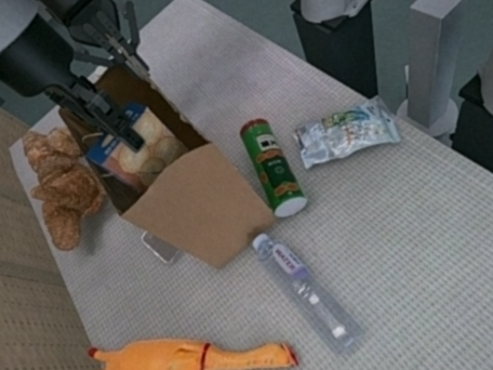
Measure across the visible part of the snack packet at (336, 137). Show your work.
Physical size ~ 18.8 cm
Edge pixels: (301, 151), (393, 116)
Size in the image = sqrt((393 - 301)**2 + (151 - 116)**2) = 98 px
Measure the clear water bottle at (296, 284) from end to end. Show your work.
Physical size ~ 21.1 cm
Edge pixels: (260, 244), (353, 346)
Size in the image = sqrt((353 - 260)**2 + (346 - 244)**2) = 138 px
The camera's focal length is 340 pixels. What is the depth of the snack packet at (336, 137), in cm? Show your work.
Depth = focal length * physical size / size in the image = 340 * 18.8 / 98 = 65.2 cm
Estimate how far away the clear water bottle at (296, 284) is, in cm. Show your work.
Depth = focal length * physical size / size in the image = 340 * 21.1 / 138 = 52.0 cm
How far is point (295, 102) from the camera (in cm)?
76.3
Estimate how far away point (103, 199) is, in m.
0.85
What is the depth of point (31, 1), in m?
0.31
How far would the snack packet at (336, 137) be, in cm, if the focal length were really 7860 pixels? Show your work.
Depth = focal length * physical size / size in the image = 7860 * 18.8 / 98 = 1507.8 cm
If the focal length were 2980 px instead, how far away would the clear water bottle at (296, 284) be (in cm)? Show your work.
Depth = focal length * physical size / size in the image = 2980 * 21.1 / 138 = 455.6 cm
